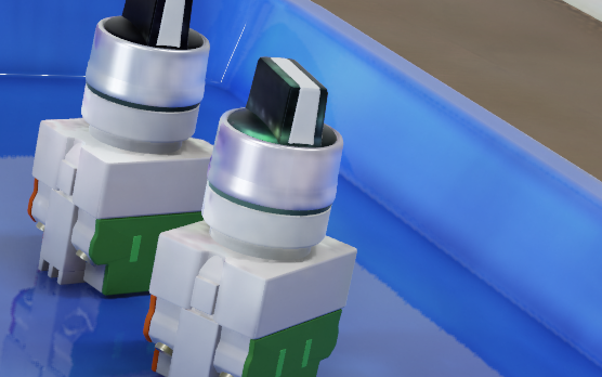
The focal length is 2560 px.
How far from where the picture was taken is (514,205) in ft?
2.237

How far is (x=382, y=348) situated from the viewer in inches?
24.31

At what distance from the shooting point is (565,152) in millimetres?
813

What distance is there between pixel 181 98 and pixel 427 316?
0.089 metres

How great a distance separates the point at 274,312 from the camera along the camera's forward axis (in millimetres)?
552

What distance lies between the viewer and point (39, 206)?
62.2 cm

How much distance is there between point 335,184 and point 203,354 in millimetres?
47

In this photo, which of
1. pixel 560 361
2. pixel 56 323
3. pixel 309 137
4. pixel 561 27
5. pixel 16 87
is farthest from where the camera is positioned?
pixel 561 27

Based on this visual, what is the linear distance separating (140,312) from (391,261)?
93mm

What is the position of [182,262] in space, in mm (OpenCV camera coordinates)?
(-26, 16, 556)

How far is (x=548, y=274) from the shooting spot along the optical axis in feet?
2.171

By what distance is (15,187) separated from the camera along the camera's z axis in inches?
26.61

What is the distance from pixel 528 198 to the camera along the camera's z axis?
0.679 m

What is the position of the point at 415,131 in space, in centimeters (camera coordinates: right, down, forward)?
(3.2, -1.6, 72.4)

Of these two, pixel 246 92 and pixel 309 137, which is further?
pixel 246 92

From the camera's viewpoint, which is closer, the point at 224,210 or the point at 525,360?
the point at 224,210

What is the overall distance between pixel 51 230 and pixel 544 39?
1.221 ft
